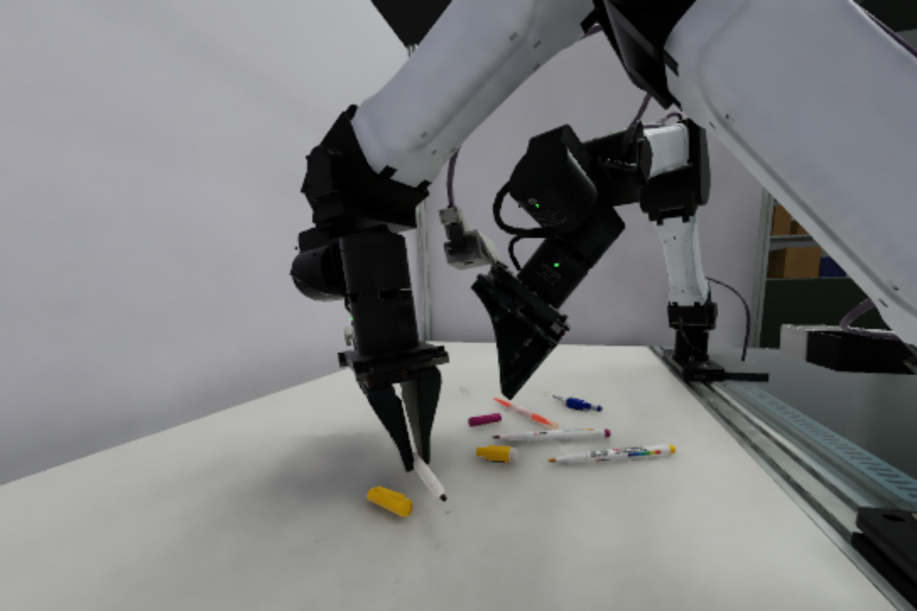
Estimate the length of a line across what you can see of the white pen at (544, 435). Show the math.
Actual span ≈ 13.6 cm
Endpoints: (493, 437), (611, 433)
Span in pixels = sqrt((611 - 493)^2 + (437 - 433)^2) = 118 px
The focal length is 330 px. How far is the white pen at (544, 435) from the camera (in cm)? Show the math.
Distance = focal length * actual span / span in pixels = 330 * 13.6 / 118 = 38.0 cm
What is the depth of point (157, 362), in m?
0.45
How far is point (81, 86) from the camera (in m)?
0.38
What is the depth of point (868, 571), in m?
0.21
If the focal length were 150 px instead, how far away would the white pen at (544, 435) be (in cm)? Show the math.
Distance = focal length * actual span / span in pixels = 150 * 13.6 / 118 = 17.3 cm
